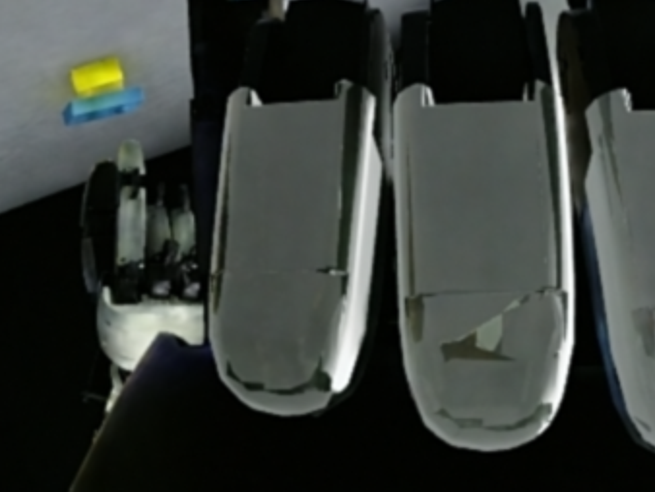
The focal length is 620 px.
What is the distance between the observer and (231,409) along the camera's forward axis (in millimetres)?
85

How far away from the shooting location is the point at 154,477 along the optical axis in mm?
76

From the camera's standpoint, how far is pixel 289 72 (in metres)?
0.071

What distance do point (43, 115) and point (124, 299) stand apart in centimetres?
14.9

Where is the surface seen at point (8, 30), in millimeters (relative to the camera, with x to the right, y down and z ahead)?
(-147, -96, 247)

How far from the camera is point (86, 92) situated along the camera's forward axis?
0.342m

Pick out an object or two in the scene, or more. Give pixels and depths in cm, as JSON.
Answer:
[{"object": "blue block", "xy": [84, 109], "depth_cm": 35.2}]

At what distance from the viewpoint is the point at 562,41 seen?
6.4 cm

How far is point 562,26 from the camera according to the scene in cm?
6.3

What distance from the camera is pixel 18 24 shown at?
0.245 m

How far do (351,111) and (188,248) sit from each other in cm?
35.1

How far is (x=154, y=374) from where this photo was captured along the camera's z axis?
0.311ft

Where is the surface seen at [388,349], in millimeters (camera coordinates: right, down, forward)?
(9, 15, 92)
